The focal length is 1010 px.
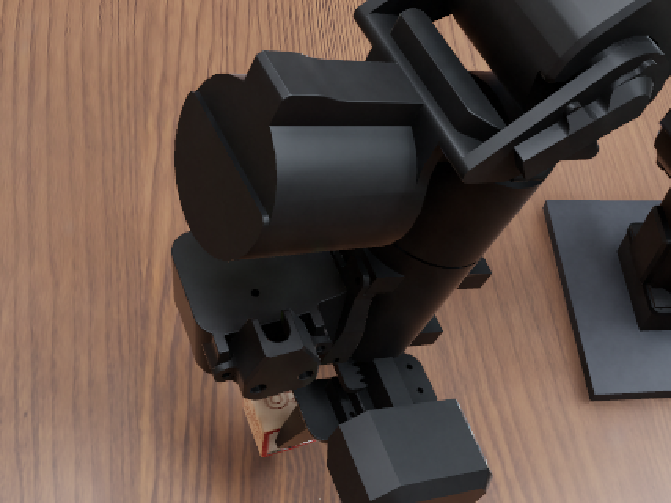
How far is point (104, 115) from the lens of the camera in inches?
25.74

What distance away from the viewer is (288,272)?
387 mm

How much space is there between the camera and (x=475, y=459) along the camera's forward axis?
0.399 m

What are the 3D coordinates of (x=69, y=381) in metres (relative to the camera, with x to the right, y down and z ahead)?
(-0.136, 0.068, 0.546)

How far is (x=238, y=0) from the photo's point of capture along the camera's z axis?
2.388ft

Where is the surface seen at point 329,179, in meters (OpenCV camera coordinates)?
(-0.001, -0.021, 0.307)

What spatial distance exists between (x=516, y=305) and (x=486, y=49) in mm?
296

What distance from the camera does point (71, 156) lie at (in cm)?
63.2

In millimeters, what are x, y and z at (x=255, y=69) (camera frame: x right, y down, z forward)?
(-22, -52, 300)

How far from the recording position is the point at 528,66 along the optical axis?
1.012 feet

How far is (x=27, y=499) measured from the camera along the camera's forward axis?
50.7cm

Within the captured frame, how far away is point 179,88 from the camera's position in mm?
674

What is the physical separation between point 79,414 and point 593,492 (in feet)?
0.898

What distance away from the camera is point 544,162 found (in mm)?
312
